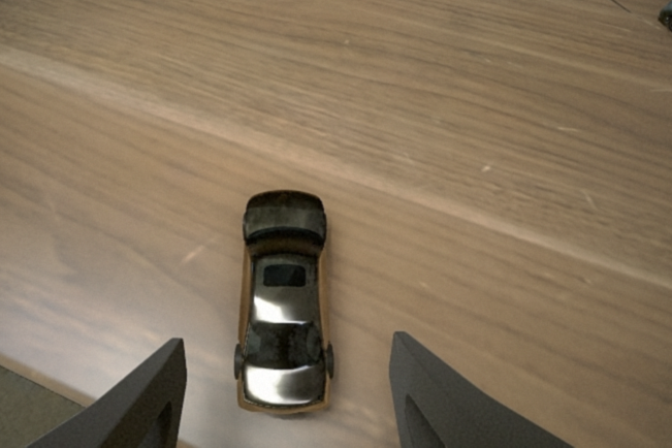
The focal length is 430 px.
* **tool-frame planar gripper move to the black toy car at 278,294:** Left: 0.3 cm, up: 0.5 cm.
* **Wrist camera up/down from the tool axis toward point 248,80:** Up.
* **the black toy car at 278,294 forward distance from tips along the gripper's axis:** 1.9 cm.
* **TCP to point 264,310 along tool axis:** 1.6 cm.
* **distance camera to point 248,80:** 20.2 cm.
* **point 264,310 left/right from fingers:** Left: 0.7 cm.
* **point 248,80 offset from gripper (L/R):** Left: 1.8 cm.
